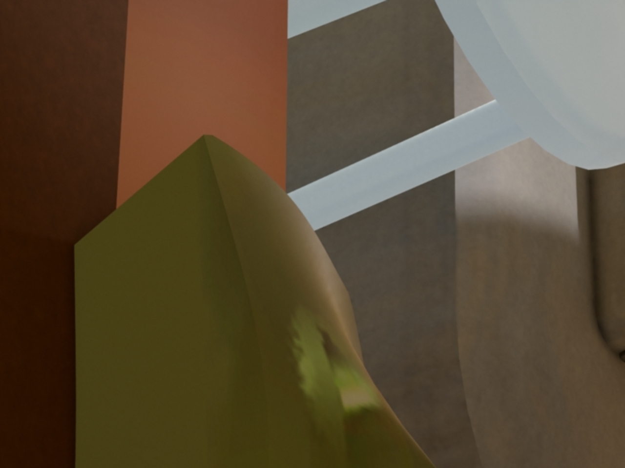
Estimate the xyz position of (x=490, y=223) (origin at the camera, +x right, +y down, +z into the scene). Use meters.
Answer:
(0.109, -0.007, 1.074)

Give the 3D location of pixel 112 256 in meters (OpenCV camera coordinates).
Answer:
(-0.045, 0.005, 0.396)

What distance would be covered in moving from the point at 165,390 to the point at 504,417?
0.68 metres

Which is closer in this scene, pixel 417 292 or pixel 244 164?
pixel 244 164

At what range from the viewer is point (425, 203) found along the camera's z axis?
3.525ft

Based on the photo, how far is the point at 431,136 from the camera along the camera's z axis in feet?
3.10

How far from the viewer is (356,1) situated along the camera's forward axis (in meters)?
0.79

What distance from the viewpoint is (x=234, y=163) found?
391 millimetres

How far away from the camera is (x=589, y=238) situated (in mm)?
1164

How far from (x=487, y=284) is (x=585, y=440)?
122 mm

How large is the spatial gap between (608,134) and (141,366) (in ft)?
1.57

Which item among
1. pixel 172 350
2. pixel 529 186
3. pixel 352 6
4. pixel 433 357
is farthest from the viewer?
pixel 529 186

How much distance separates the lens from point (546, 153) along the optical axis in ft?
3.75

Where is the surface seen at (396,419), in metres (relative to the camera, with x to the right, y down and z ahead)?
(0.019, 0.042, 0.392)

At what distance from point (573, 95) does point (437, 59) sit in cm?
33.5

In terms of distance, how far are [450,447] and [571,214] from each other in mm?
210

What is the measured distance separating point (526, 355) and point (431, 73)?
0.634 feet

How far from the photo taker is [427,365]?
1.03 m

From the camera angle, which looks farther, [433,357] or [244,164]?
[433,357]

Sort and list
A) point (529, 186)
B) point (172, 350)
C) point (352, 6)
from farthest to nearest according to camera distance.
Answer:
point (529, 186) → point (352, 6) → point (172, 350)

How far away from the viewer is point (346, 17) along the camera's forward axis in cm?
117.2

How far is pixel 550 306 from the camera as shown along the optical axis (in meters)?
1.09

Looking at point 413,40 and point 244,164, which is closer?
point 244,164
